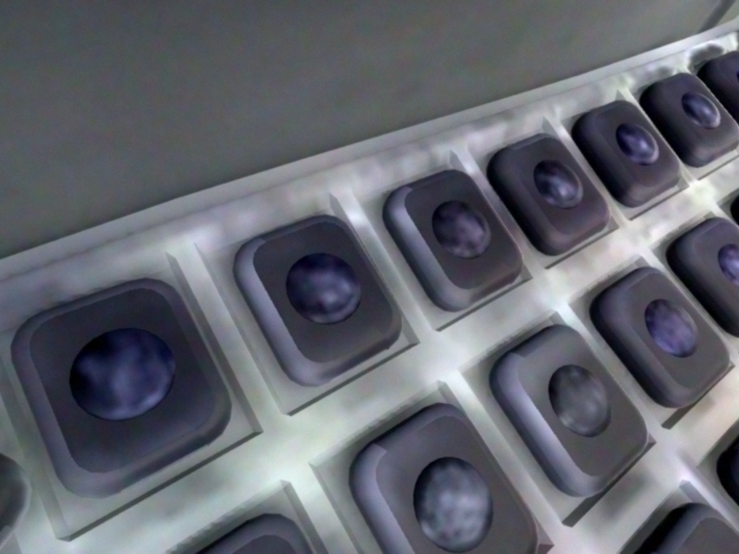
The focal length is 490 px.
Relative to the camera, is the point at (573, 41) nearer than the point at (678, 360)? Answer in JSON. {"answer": false}
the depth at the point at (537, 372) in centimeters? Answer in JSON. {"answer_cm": 15.5}
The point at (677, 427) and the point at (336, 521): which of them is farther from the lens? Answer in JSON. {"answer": "point at (677, 427)"}
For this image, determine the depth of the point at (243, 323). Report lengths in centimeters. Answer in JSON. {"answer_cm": 14.6}
